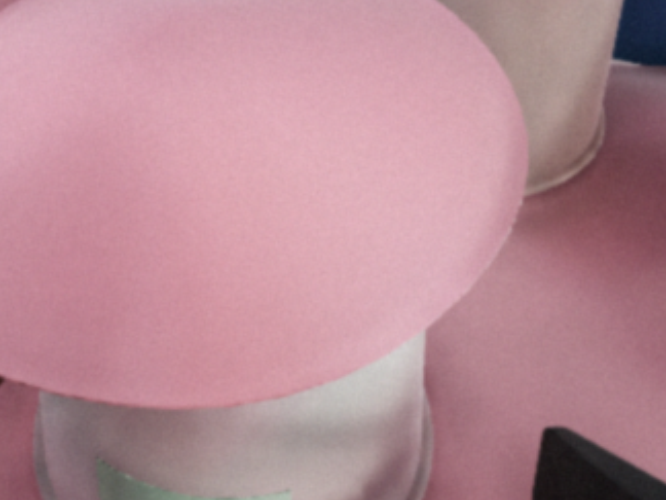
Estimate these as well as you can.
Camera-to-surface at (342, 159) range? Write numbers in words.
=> eight centimetres
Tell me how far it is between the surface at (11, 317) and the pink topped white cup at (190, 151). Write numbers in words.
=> two centimetres
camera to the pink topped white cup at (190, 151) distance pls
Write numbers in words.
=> eight centimetres
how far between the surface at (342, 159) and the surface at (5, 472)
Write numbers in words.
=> nine centimetres
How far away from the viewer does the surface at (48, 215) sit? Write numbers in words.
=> eight centimetres
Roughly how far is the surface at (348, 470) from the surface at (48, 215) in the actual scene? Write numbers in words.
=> six centimetres
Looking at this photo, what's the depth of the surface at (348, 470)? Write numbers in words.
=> eleven centimetres
